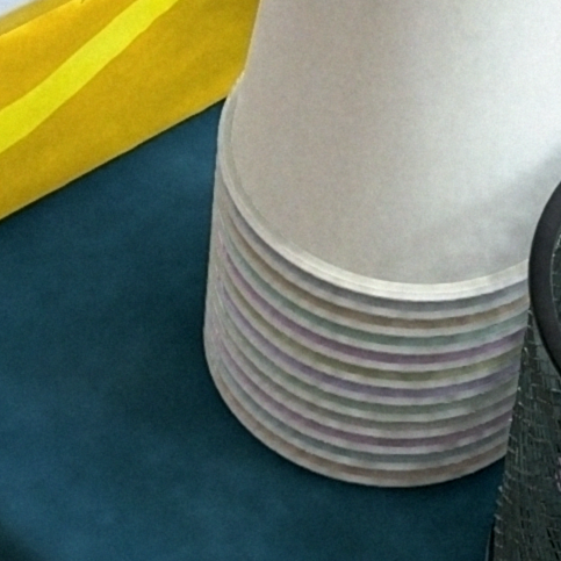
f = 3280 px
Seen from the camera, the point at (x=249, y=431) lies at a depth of 65.5 cm.
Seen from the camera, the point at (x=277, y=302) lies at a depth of 61.7 cm.
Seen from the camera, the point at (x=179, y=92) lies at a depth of 69.5 cm.
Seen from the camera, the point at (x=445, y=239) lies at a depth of 59.3 cm.
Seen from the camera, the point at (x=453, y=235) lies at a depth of 59.2 cm.
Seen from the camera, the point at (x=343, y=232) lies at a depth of 59.5 cm.
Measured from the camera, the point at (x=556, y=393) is 56.0 cm away.
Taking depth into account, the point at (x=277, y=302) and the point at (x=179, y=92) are 9.2 cm apart.
